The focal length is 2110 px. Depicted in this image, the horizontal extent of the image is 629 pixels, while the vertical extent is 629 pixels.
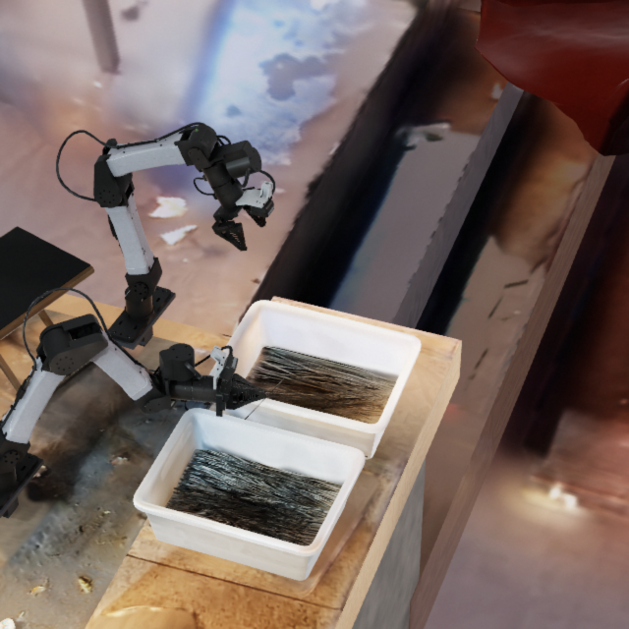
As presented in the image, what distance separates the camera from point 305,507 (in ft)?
14.47

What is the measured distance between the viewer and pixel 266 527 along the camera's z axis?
4.36 m

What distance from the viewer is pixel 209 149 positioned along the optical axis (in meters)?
4.56

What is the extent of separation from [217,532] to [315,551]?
8.16 inches

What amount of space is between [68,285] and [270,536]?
0.80m

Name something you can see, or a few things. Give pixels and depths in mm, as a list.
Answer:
- white tray (182,446): 4484 mm

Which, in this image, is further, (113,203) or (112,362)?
(113,203)

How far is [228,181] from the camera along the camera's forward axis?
4.62m

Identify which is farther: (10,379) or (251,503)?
(10,379)

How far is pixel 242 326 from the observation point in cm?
473.3

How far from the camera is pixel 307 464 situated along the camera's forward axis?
4.48 metres

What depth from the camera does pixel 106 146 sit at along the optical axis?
15.326 feet

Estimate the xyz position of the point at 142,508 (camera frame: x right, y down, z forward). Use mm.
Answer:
(-351, 395, 4304)

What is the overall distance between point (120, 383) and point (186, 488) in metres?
0.27

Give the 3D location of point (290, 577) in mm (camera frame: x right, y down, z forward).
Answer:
(-49, 538, 4322)

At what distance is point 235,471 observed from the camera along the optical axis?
4490 mm

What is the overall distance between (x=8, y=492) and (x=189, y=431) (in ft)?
1.33
